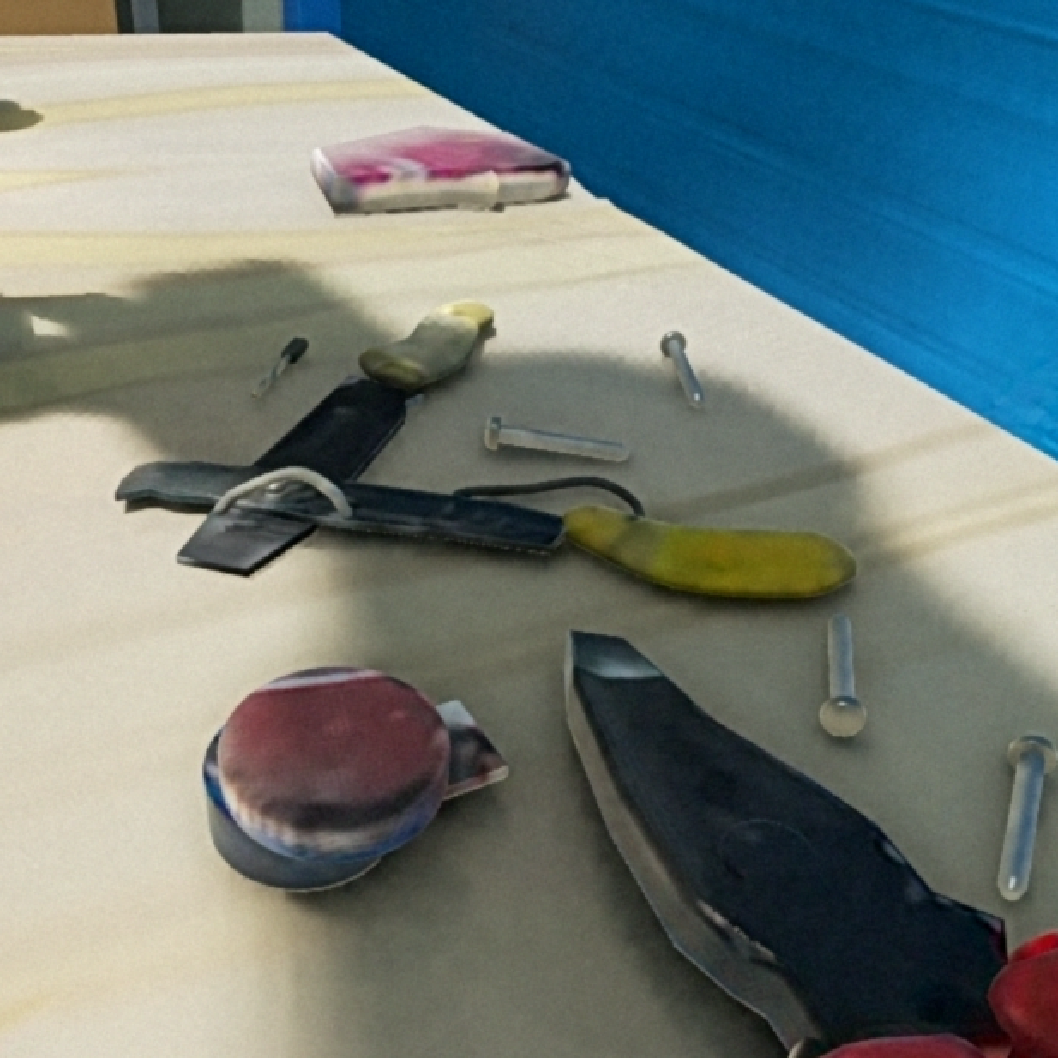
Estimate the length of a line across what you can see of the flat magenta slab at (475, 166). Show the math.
Real size ~ 8.9 cm
Opposite edges: (312, 172), (569, 163)
Size in pixels = sqrt((569 - 312)**2 + (172 - 163)**2) = 257 px
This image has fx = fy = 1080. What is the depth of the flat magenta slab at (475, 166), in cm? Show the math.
Distance = focal length * real size / size in pixels = 1080 * 8.9 / 257 = 37.4 cm
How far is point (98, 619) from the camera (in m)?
0.182
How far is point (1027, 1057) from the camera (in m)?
0.111
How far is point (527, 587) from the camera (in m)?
0.199
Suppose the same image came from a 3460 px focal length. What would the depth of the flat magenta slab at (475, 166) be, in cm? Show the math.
Distance = focal length * real size / size in pixels = 3460 * 8.9 / 257 = 119.8 cm
